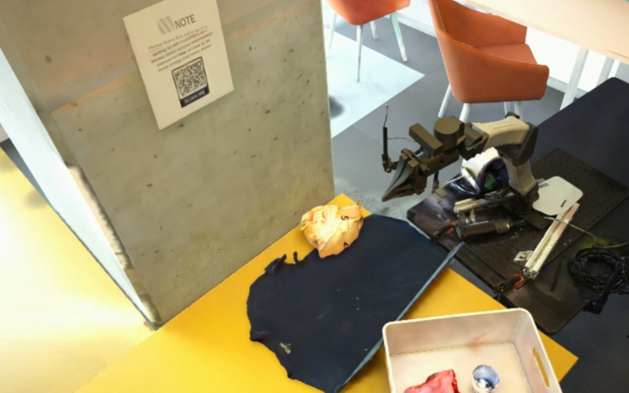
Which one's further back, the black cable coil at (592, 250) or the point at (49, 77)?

black cable coil at (592, 250)

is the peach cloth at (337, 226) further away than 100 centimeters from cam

yes

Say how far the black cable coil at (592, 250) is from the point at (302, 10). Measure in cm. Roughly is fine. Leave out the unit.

114

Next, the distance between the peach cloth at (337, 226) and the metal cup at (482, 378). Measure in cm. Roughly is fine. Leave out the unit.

60

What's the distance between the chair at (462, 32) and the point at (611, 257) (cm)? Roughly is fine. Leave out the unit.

165

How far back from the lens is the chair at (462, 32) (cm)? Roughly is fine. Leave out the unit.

294

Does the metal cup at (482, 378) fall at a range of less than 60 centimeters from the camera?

no

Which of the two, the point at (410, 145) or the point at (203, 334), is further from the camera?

point at (410, 145)

